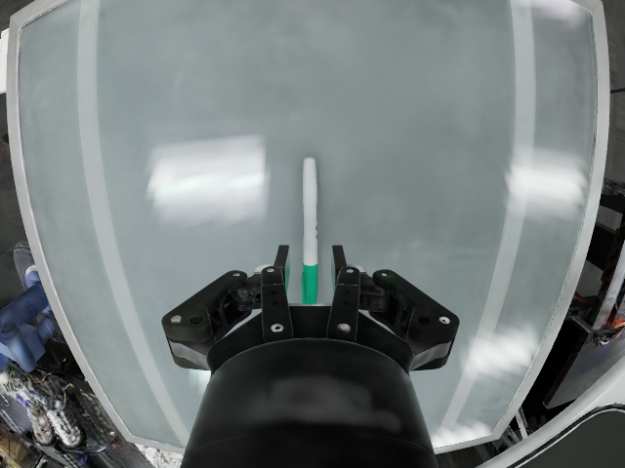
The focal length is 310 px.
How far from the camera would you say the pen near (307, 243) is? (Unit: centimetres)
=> 24.1 centimetres
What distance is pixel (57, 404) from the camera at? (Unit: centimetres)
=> 104.6 centimetres
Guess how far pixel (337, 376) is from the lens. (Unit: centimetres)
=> 6.9 centimetres
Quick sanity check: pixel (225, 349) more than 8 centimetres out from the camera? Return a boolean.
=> true
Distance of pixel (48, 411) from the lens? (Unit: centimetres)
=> 96.4 centimetres
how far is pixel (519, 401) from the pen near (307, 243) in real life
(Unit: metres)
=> 0.418 metres
